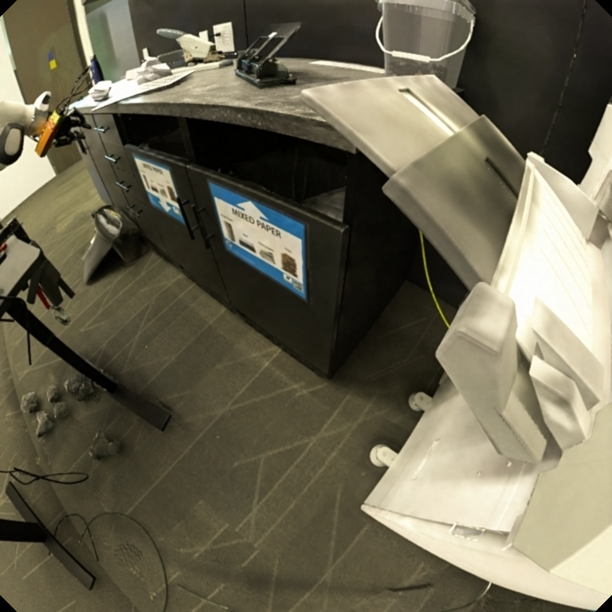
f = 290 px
the point at (x=45, y=371) to the bin door near (x=178, y=224) straight line: 106.2cm
the point at (x=492, y=375) to the drawer near (x=112, y=129) straight line: 122.8cm
the point at (x=342, y=487) to the point at (x=459, y=255) straight line: 86.9cm
the point at (x=316, y=409) to the point at (x=181, y=25) straight line: 192.5cm
